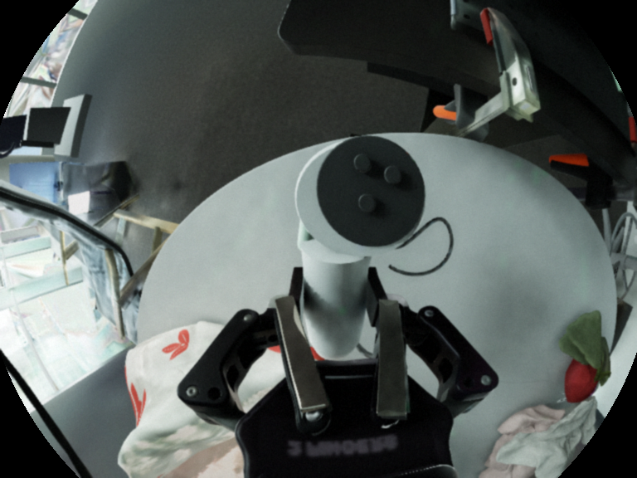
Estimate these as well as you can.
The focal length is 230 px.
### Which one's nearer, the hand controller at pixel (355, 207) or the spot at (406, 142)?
the hand controller at pixel (355, 207)

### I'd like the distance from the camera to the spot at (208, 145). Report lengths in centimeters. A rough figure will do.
102 cm

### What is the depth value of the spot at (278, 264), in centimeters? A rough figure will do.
24 cm

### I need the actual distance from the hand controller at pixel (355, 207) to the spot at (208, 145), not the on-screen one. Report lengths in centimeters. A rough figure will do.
116 cm

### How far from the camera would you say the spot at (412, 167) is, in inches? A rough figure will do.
4 in

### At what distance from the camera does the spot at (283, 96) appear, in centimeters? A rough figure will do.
92 cm

